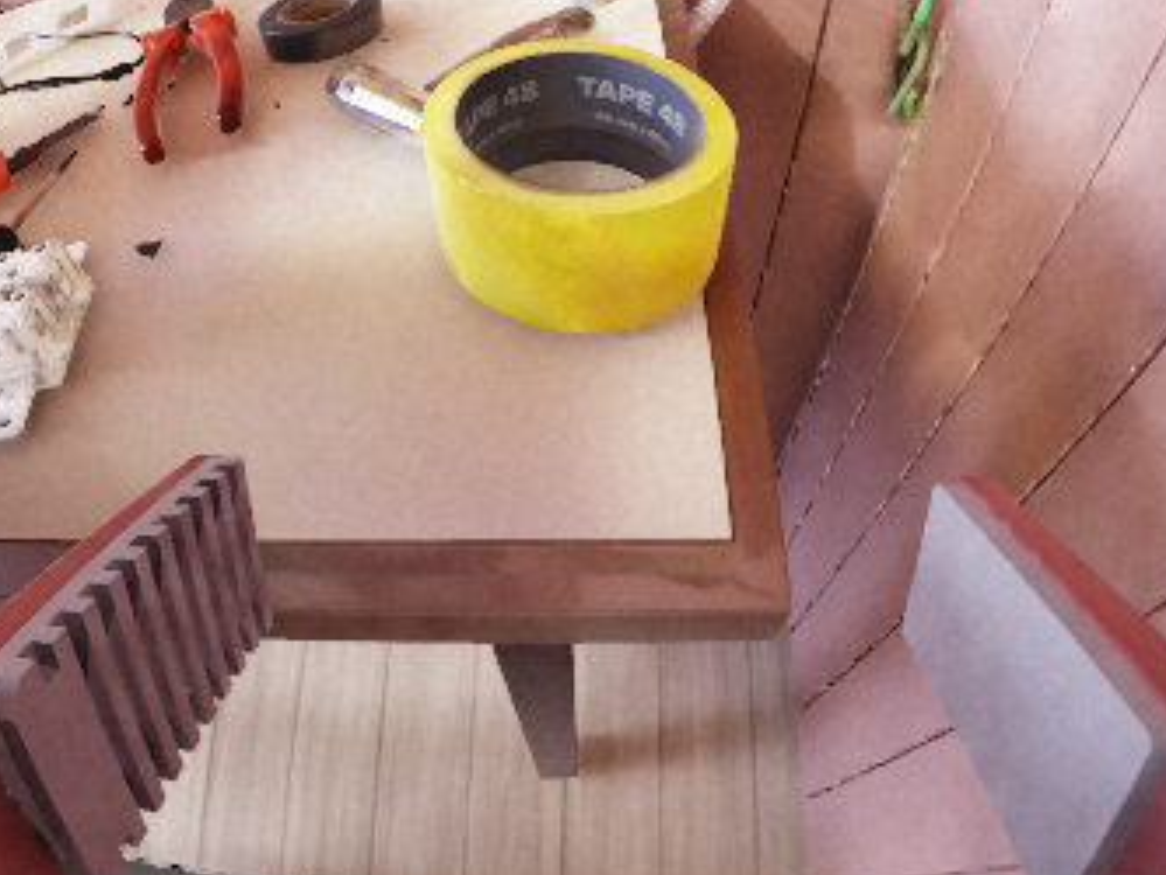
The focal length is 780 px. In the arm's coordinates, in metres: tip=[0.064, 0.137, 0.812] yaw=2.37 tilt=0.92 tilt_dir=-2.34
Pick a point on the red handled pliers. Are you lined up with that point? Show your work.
Red handled pliers: at (194, 12)
Spot straight below the gripper: (581, 859)
Error right in the picture ≈ -0.234 m
Error up in the picture ≈ 0.367 m
Picture right, in the arm's axes = (cos(yaw), sin(yaw)) = (cos(2.37), sin(2.37)) = (-0.717, 0.697)
Picture up, in the arm's axes = (-sin(yaw), cos(yaw)) = (-0.697, -0.717)
Move = error right × picture right + error up × picture up = -0.234 × (-0.717, 0.697) + 0.367 × (-0.697, -0.717) = (-0.088, -0.426) m
New position = tip + move = (0.064, 0.137) + (-0.088, -0.426) = (-0.024, -0.289) m
Distance to move = √((-0.088)² + (-0.426)²) = 0.435 m
Lined up (within 0.02 m)? 0.435 ≥ 0.02, so no
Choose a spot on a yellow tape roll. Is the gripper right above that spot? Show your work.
Yellow tape roll: at (639, 131)
Spot straight below the gripper: (581, 859)
Error right in the picture ≈ 0.011 m
Error up in the picture ≈ 0.211 m
Picture right, in the arm's axes = (cos(yaw), sin(yaw)) = (cos(2.37), sin(2.37)) = (-0.717, 0.697)
Picture up, in the arm's axes = (-sin(yaw), cos(yaw)) = (-0.697, -0.717)
Move = error right × picture right + error up × picture up = 0.011 × (-0.717, 0.697) + 0.211 × (-0.697, -0.717) = (-0.155, -0.144) m
New position = tip + move = (0.064, 0.137) + (-0.155, -0.144) = (-0.091, -0.007) m
Distance to move = √((-0.155)² + (-0.144)²) = 0.212 m
Lined up (within 0.02 m)? 0.212 ≥ 0.02, so no
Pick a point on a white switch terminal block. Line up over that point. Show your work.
White switch terminal block: at (12, 313)
Spot straight below the gripper: (581, 859)
Error right in the picture ≈ -0.203 m
Error up in the picture ≈ 0.121 m
Picture right, in the arm's axes = (cos(yaw), sin(yaw)) = (cos(2.37), sin(2.37)) = (-0.717, 0.697)
Picture up, in the arm's axes = (-sin(yaw), cos(yaw)) = (-0.697, -0.717)
Move = error right × picture right + error up × picture up = -0.203 × (-0.717, 0.697) + 0.121 × (-0.697, -0.717) = (0.061, -0.228) m
New position = tip + move = (0.064, 0.137) + (0.061, -0.228) = (0.125, -0.091) m
Distance to move = √(0.061² + (-0.228)²) = 0.236 m
Already lined up (within 0.02 m)? 0.236 ≥ 0.02, so no
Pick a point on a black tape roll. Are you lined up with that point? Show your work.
Black tape roll: at (313, 40)
Spot straight below the gripper: (581, 859)
Error right in the picture ≈ -0.143 m
Error up in the picture ≈ 0.310 m
Picture right, in the arm's axes = (cos(yaw), sin(yaw)) = (cos(2.37), sin(2.37)) = (-0.717, 0.697)
Picture up, in the arm's axes = (-sin(yaw), cos(yaw)) = (-0.697, -0.717)
Move = error right × picture right + error up × picture up = -0.143 × (-0.717, 0.697) + 0.310 × (-0.697, -0.717) = (-0.114, -0.322) m
New position = tip + move = (0.064, 0.137) + (-0.114, -0.322) = (-0.050, -0.185) m
Distance to move = √((-0.114)² + (-0.322)²) = 0.342 m
Lined up (within 0.02 m)? 0.342 ≥ 0.02, so no
